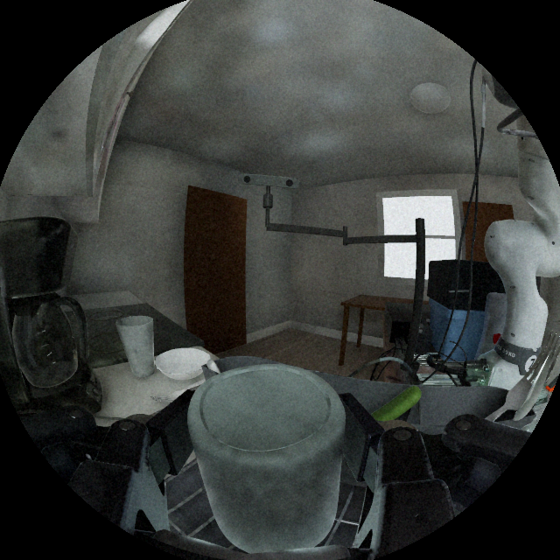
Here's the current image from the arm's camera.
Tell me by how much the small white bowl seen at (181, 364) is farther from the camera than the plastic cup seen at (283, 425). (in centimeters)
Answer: 38.2 cm
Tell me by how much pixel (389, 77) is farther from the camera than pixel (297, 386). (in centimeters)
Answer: 64.0 cm
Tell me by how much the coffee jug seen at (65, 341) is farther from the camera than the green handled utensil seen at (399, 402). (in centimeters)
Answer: 7.0 cm
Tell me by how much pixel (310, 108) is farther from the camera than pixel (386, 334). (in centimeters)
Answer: 34.1 cm
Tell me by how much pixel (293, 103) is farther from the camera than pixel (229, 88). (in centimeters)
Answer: 20.4 cm
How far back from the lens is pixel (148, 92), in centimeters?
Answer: 79.4 cm
